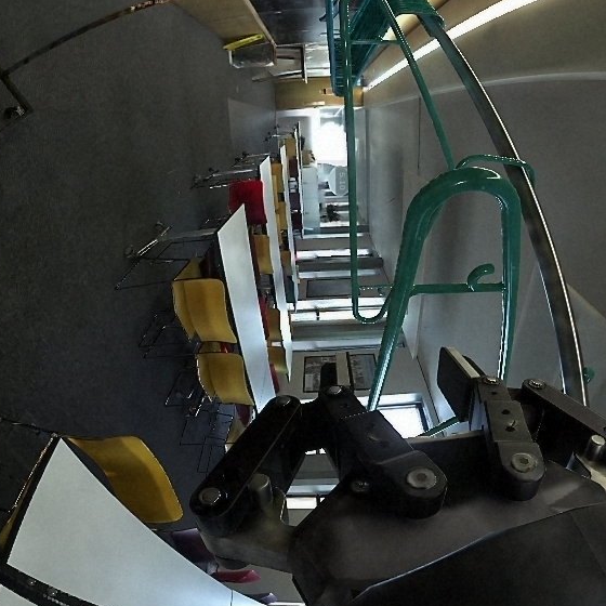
depth of the green hanger at column 510, row 233 ... 11.3 cm
depth of the point at column 58, row 310 ... 142.1 cm
depth of the point at column 503, row 416 ... 8.3 cm
depth of the yellow chair at column 144, row 486 ... 101.7 cm
